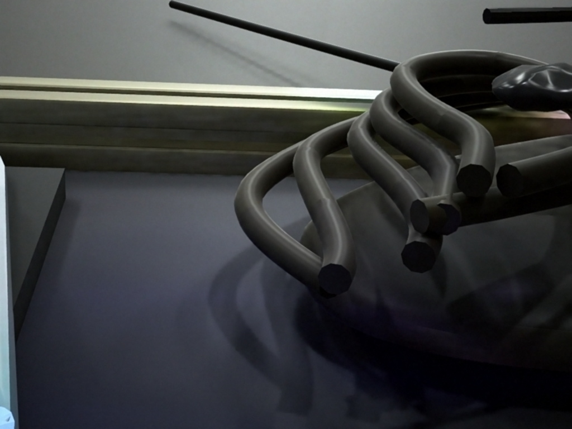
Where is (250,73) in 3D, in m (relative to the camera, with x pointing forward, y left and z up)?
(0.603, 0.021, 0.084)

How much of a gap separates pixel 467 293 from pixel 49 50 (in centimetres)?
45.4

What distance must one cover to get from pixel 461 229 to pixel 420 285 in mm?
25

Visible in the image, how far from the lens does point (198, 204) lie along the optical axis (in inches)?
12.61

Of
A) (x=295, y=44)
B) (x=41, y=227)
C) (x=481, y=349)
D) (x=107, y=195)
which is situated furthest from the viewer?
(x=295, y=44)

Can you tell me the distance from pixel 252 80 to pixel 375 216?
341 millimetres

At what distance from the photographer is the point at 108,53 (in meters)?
0.624

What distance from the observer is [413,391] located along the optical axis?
0.750 ft

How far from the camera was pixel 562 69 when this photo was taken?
25.1 cm

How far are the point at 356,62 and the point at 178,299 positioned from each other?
0.402 meters

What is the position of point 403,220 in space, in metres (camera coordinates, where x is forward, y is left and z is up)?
(0.256, -0.030, -0.001)

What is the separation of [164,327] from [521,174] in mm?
99

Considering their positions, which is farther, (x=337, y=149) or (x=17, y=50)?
(x=17, y=50)

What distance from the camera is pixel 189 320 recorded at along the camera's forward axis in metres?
0.253

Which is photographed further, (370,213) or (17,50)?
(17,50)

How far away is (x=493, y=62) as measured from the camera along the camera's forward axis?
28.5 cm

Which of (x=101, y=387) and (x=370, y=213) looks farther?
(x=370, y=213)

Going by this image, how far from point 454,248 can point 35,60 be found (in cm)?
41.9

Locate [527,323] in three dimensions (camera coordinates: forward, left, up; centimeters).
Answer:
(22.2, -5.3, -2.4)

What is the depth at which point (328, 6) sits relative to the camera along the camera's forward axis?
79.0cm

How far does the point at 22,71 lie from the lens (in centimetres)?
57.8

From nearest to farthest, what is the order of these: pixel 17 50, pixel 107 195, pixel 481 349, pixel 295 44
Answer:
1. pixel 481 349
2. pixel 107 195
3. pixel 17 50
4. pixel 295 44

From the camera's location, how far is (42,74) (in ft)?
1.890
